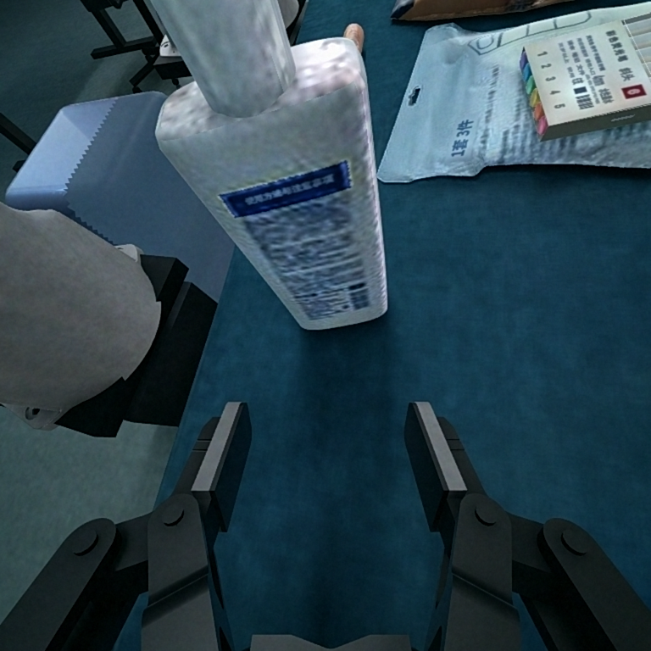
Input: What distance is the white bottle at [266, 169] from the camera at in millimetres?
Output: Estimated at 107 millimeters.
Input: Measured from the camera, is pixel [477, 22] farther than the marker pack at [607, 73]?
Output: Yes
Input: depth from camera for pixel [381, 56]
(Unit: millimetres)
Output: I'd say 373 millimeters.
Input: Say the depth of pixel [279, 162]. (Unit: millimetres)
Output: Roughly 105 millimeters.
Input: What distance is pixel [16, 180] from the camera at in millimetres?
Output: 397 millimeters or so.
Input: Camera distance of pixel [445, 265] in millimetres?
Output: Roughly 250 millimeters from the viewpoint.
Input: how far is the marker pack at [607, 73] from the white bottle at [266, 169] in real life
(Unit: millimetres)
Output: Best guess: 294 millimeters.
